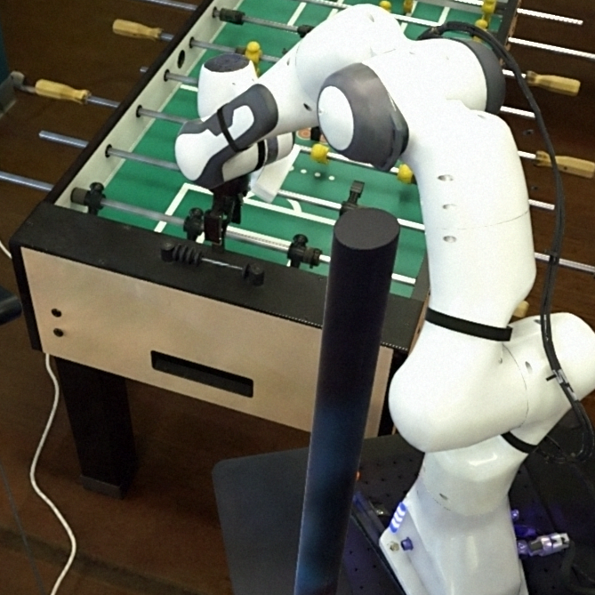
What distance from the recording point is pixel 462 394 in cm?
98.2

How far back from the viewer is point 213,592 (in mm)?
2152

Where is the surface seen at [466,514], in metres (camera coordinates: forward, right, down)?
(1.161, 0.205, 0.263)

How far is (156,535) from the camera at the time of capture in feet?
7.352

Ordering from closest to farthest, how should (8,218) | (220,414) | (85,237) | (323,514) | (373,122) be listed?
1. (323,514)
2. (373,122)
3. (85,237)
4. (220,414)
5. (8,218)

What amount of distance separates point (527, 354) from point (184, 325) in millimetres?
800

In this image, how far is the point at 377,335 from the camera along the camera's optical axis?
51.0 cm

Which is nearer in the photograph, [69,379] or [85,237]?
[85,237]

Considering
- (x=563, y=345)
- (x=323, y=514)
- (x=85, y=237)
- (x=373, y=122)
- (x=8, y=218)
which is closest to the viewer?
(x=323, y=514)

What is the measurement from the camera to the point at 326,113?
0.980 m

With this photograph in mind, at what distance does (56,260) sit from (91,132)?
5.677 feet

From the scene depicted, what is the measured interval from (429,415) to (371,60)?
37.5 centimetres

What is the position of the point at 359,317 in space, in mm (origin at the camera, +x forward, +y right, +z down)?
(489, 32, 10)

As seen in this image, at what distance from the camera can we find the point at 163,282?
162.3cm

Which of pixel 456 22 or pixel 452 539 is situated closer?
pixel 456 22

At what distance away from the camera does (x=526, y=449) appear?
1086mm

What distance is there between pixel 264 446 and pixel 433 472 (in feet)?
4.301

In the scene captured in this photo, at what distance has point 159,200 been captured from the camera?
1.941 m

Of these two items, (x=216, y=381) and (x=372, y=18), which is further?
(x=216, y=381)

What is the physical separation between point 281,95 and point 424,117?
0.246 metres

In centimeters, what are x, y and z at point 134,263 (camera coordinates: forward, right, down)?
(164.9, -28.5, -5.9)

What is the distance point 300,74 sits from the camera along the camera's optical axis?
3.653 feet

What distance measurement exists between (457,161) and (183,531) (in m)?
1.546
